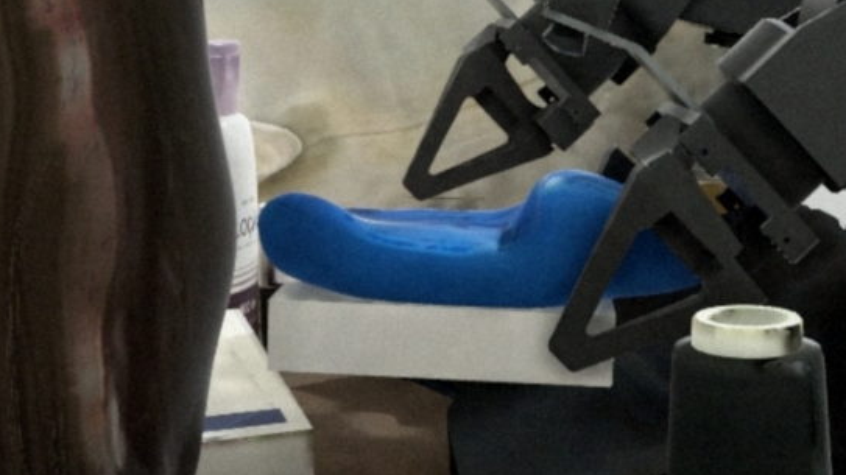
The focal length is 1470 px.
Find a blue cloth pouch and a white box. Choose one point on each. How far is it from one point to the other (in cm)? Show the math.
Blue cloth pouch: at (564, 226), depth ~ 55.3 cm
White box: at (309, 312), depth ~ 55.3 cm
Gap across the image ~ 10.1 cm
Depth gap = 55.3 - 55.3 = 0.0 cm
Distance = sqrt(gap across the image**2 + depth gap**2) = sqrt(10.1**2 + 0.0**2) = 10.1 cm
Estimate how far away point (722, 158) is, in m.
0.534
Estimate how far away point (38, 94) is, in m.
0.391
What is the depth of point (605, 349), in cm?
55.2
